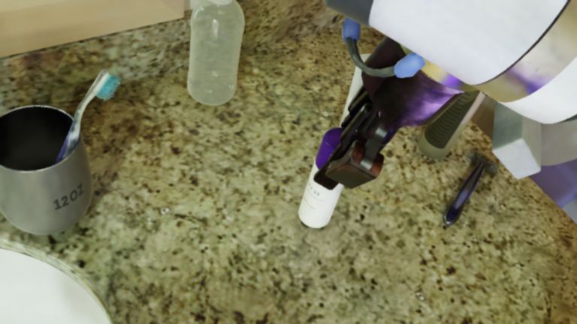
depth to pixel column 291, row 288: 57 cm.
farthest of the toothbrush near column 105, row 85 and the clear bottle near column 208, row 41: The clear bottle.
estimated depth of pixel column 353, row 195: 66 cm.
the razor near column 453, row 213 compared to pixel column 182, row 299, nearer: Pixel column 182, row 299.
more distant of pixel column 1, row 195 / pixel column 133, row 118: Pixel column 133, row 118.
